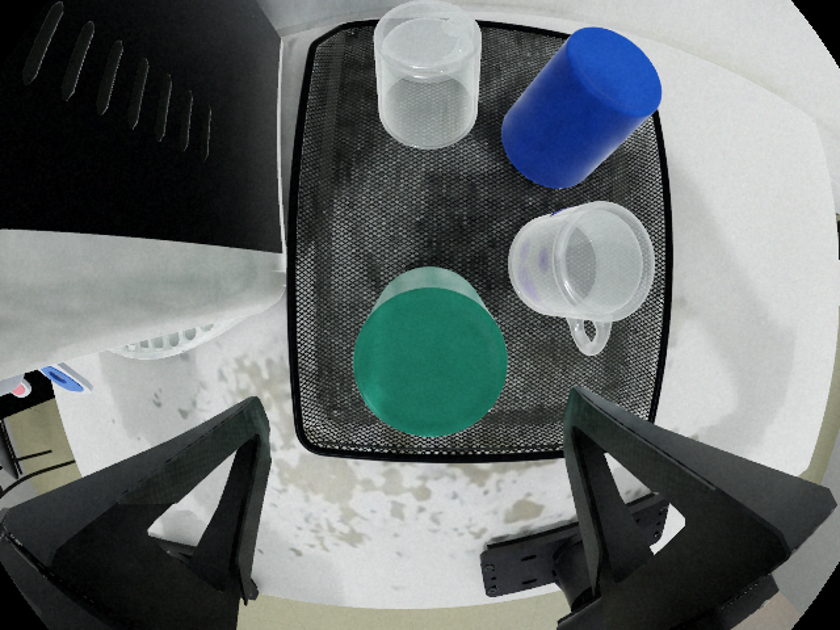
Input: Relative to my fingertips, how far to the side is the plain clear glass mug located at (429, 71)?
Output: Right by 0.9 cm
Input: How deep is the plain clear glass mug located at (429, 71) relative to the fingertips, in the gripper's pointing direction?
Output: Approximately 10.0 cm
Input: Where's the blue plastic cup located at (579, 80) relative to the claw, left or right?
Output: Right
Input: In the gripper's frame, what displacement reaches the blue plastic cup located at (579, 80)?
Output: Right by 7.6 cm, up by 11.1 cm, forward by 7.7 cm
